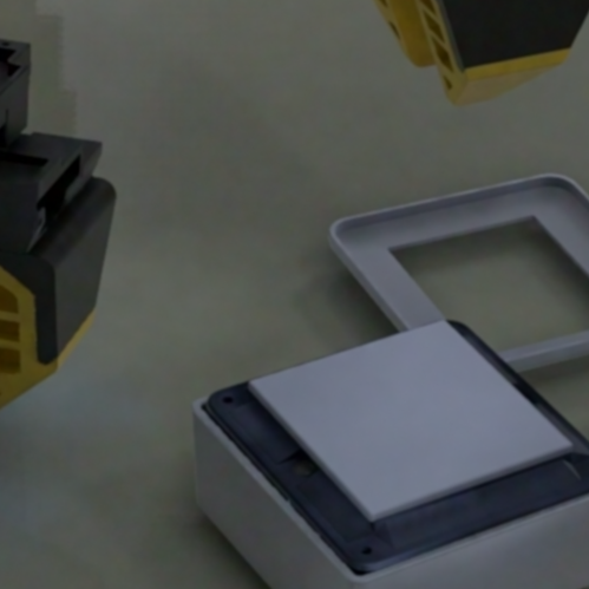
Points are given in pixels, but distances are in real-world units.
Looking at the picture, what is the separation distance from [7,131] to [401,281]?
0.173 m

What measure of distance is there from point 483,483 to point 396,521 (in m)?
0.027

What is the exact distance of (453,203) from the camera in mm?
891

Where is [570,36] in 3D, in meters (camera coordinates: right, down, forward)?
(0.082, -0.077, 0.825)

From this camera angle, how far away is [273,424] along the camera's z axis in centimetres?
73.8

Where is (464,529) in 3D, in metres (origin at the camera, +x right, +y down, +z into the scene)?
(0.043, 0.060, 0.708)

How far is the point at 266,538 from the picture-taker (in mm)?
734

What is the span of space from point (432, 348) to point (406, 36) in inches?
5.50

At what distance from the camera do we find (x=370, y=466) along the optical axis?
0.718 metres

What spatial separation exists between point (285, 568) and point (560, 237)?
0.198m

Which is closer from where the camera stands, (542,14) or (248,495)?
(248,495)

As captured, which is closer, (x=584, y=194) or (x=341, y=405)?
(x=341, y=405)

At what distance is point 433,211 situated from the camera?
0.889m

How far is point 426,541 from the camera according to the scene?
704mm

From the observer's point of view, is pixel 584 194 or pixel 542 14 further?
pixel 584 194

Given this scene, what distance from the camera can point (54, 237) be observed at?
72.9 centimetres

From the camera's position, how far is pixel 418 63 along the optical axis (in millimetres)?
870

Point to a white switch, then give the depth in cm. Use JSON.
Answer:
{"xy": [411, 440], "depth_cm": 72.7}
